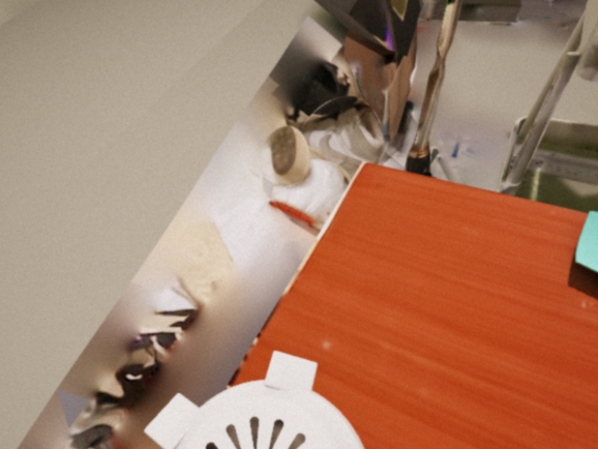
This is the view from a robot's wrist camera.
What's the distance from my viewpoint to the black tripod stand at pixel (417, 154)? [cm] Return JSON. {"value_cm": 69.7}
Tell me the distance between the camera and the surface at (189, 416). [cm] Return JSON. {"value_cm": 13.7}
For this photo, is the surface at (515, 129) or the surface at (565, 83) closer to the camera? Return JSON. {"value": "surface at (565, 83)"}
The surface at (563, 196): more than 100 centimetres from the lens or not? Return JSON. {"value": false}
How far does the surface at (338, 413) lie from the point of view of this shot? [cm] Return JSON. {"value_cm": 13.6}
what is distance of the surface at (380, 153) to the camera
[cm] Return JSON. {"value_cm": 75.6}
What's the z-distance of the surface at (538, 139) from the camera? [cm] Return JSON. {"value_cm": 56.3}
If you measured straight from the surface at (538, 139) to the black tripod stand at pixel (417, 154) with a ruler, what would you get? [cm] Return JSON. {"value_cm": 18.9}
